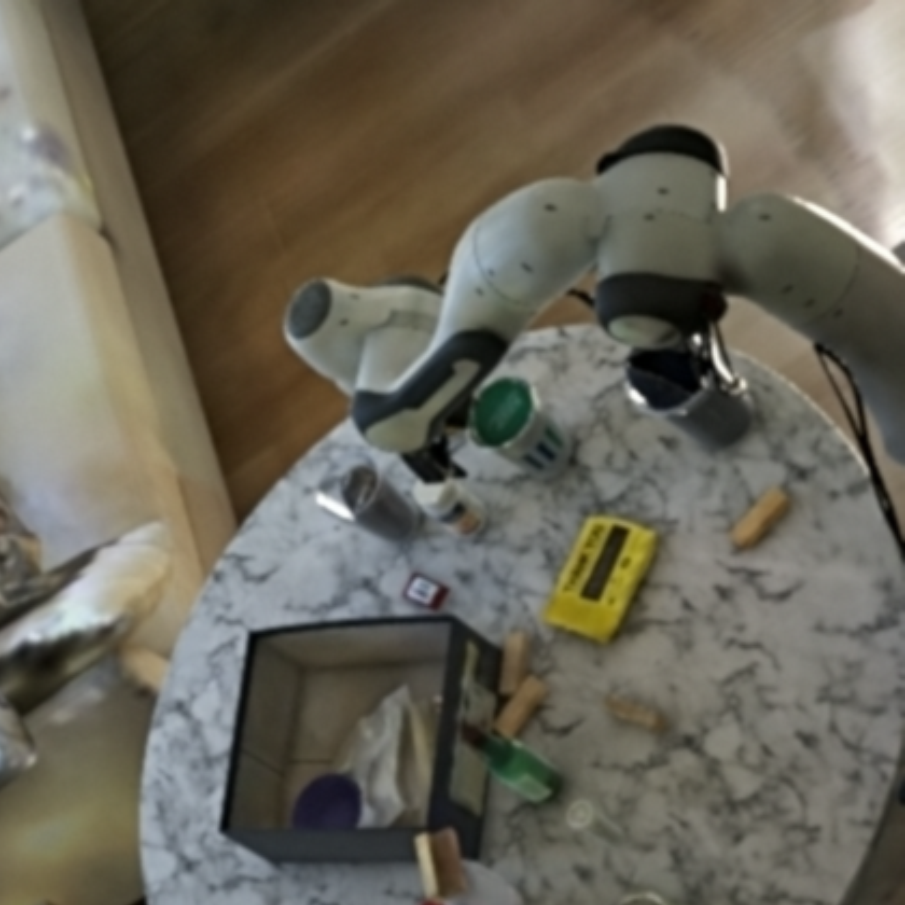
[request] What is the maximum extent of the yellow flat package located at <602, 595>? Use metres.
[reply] Looks like 0.14 m.
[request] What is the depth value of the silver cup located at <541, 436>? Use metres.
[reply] It's 3.52 m away.
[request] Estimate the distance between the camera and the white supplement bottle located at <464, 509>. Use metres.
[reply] 3.59 m from the camera.
